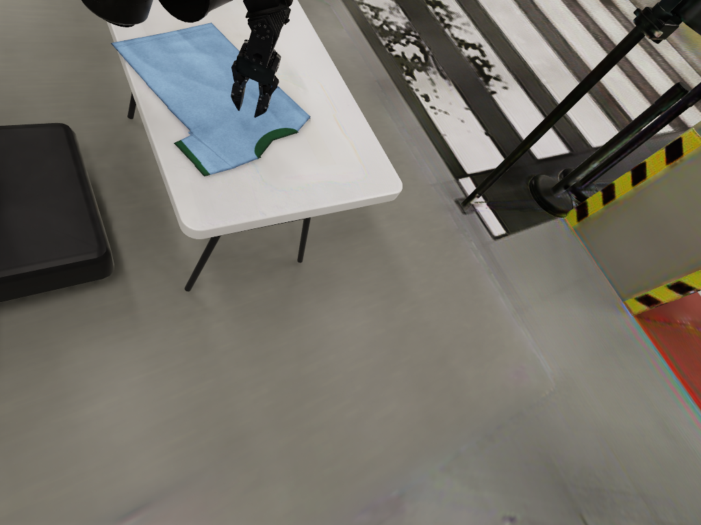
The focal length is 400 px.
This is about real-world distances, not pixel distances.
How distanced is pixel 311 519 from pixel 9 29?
2376mm

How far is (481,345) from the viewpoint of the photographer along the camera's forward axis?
1.930 meters

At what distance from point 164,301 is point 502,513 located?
5.070ft

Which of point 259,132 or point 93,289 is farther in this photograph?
point 93,289

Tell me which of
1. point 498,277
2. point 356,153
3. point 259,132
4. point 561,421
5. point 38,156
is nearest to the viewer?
point 259,132

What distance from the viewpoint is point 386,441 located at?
1.555 metres

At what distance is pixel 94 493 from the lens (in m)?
1.178

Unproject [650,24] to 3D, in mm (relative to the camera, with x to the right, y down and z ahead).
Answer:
(1040, -825, 1400)

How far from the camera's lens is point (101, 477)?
1.200 metres

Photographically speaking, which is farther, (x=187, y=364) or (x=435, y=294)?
(x=435, y=294)

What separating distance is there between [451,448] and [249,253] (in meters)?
1.157

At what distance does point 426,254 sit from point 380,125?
0.871m

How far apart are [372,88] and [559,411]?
2091mm

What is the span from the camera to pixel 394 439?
1.571 meters

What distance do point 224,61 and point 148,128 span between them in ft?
1.060

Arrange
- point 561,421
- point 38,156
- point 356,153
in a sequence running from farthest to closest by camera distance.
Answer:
point 561,421
point 38,156
point 356,153

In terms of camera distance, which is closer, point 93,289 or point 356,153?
point 356,153

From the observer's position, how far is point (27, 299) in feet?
4.398

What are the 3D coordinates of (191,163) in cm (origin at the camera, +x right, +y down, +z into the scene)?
(-36.1, -22.4, 91.7)

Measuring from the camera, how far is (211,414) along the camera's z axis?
54.38 inches

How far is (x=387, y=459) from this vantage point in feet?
5.003

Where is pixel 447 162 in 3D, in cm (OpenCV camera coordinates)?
(59.3, -61.4, 247.2)

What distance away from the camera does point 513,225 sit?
2427 mm
